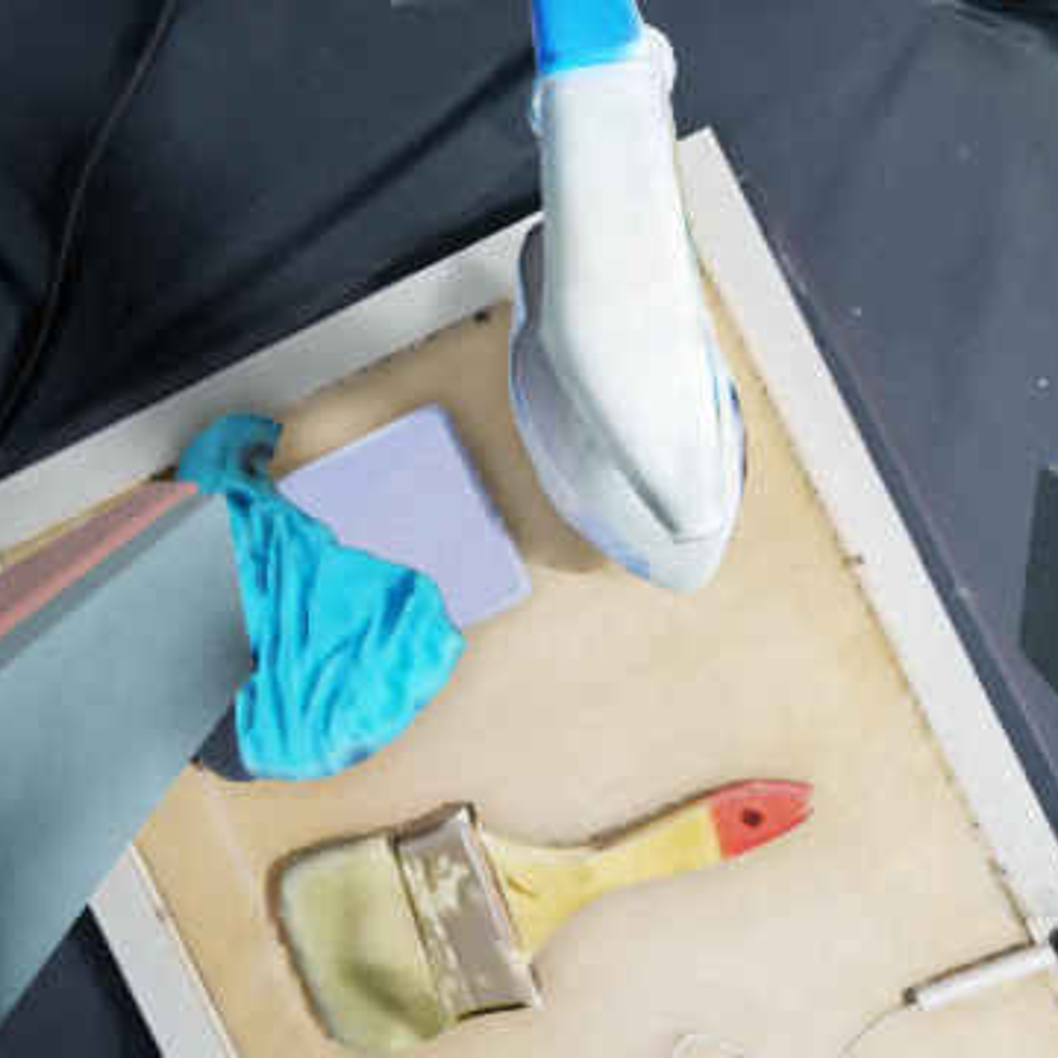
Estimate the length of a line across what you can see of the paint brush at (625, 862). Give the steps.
Physical size ≈ 17.5 cm
Opposite edges: (302, 968), (816, 800)
Apparent size = √((816 - 302)² + (968 - 800)²) = 541 px
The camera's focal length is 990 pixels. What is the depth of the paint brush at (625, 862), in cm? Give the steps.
Distance = focal length · physical size / apparent size = 990 · 17.5 / 541 = 32.0 cm
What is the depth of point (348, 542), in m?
0.326
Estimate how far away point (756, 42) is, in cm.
36.7
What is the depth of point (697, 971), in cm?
33.4
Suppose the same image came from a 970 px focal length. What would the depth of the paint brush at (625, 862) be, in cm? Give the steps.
Distance = focal length · physical size / apparent size = 970 · 17.5 / 541 = 31.4 cm
